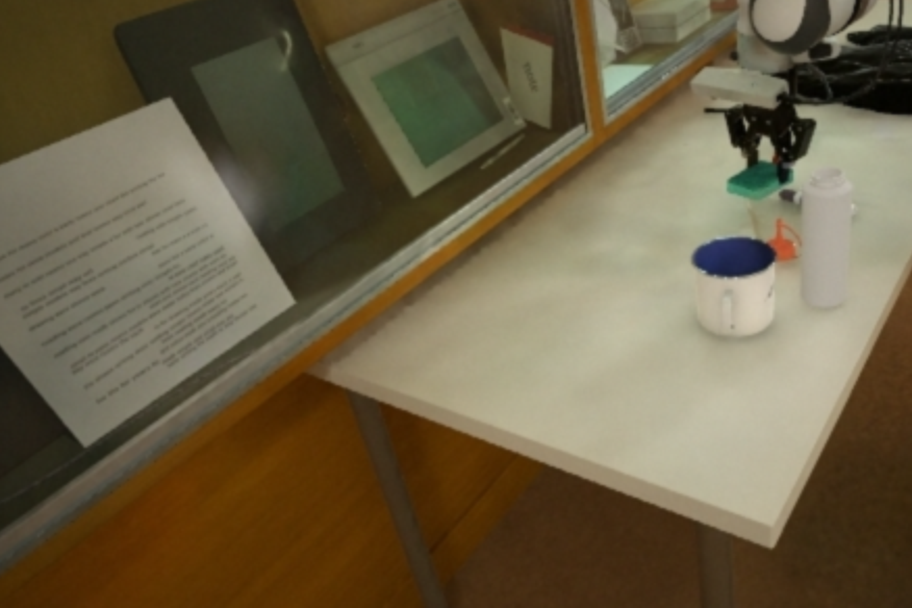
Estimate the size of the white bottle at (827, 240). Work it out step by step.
Physical size ≈ 16.9 cm
Endpoints: (827, 167), (827, 308)
Size in pixels = 308 − 167 = 141 px
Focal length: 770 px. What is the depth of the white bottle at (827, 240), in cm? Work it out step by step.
Depth = focal length × physical size ÷ size in pixels = 770 × 16.9 ÷ 141 = 92.3 cm
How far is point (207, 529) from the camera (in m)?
1.087
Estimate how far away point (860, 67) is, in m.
1.505
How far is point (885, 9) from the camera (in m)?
1.979
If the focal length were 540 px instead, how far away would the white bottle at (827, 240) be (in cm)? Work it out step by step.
Depth = focal length × physical size ÷ size in pixels = 540 × 16.9 ÷ 141 = 64.7 cm
